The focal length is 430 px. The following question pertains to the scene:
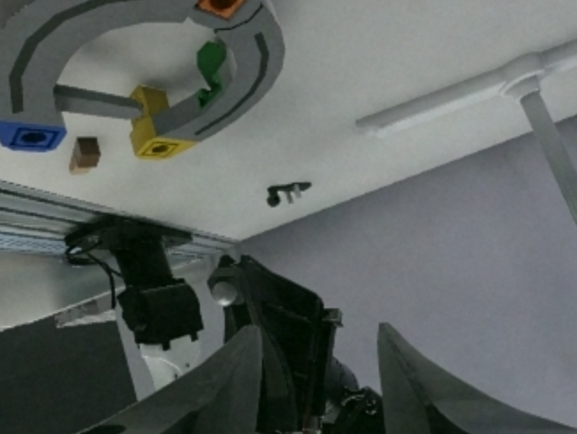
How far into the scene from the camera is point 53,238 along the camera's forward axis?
55.5 cm

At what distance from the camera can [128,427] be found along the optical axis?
0.073 meters

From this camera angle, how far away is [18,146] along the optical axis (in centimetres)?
26.7

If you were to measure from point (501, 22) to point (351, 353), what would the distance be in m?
0.616

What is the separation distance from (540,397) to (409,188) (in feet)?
1.466

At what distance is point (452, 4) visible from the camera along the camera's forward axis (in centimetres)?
32.6

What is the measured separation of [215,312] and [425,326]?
1.380 ft

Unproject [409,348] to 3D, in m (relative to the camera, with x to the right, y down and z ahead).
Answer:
(0.034, 0.036, 0.112)

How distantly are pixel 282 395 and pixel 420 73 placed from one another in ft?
1.047

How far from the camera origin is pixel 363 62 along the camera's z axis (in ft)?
1.214

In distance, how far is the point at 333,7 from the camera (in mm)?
295

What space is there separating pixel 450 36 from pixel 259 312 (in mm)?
282

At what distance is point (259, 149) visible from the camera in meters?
0.479

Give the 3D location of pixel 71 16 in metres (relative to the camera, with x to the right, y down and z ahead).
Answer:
(-0.084, -0.079, 0.191)

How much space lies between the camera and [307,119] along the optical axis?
442 millimetres

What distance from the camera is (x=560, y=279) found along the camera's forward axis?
72.4 centimetres

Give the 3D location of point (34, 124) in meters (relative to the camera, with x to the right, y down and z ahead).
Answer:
(-0.133, -0.047, 0.252)
